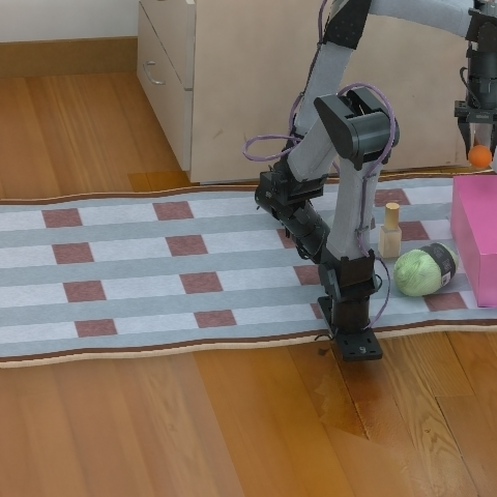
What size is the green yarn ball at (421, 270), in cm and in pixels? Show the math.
Physical span ≈ 12.2 cm
Endpoints: (395, 284), (455, 254)
Span in the image = √((455 - 395)² + (284 - 254)²) = 67 px
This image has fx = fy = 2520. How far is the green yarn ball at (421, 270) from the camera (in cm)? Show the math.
Distance = focal length · physical span / span in the image = 2520 · 12.2 / 67 = 458.9 cm
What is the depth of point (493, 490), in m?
3.933
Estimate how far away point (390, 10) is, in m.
4.428
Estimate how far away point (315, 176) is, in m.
4.248
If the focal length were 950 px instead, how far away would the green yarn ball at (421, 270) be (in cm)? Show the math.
Distance = focal length · physical span / span in the image = 950 · 12.2 / 67 = 173.0 cm
